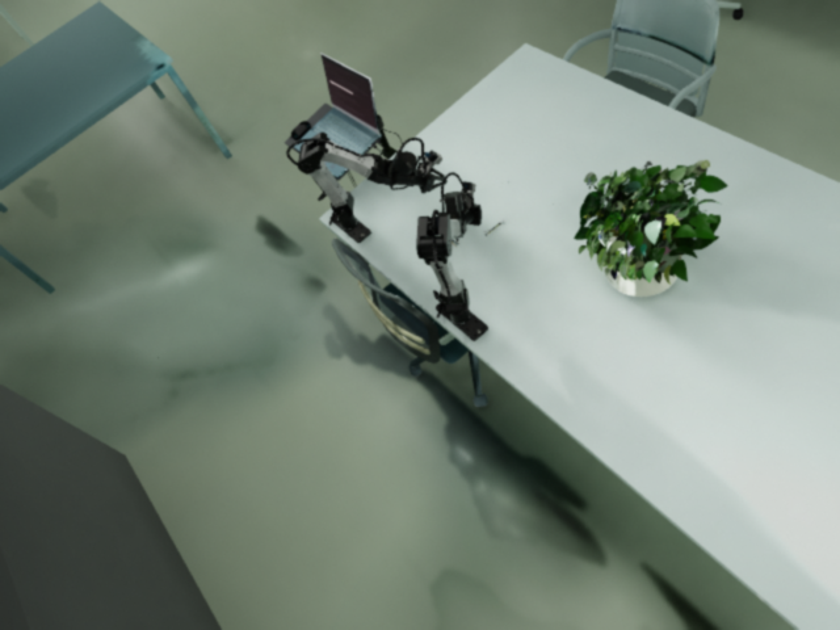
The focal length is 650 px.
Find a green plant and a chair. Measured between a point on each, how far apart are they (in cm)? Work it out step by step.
Green plant: pixel (646, 242), depth ~ 188.5 cm
Chair: pixel (419, 326), depth ~ 238.4 cm
Offset in the image plane ~ 70.7 cm
Depth offset = 238.4 - 188.5 = 49.9 cm
Distance = sqrt(offset in the image plane**2 + depth offset**2) = sqrt(70.7**2 + 49.9**2) = 86.5 cm
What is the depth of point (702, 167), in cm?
181.3
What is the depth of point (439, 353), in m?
2.409
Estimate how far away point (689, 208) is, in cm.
180.5
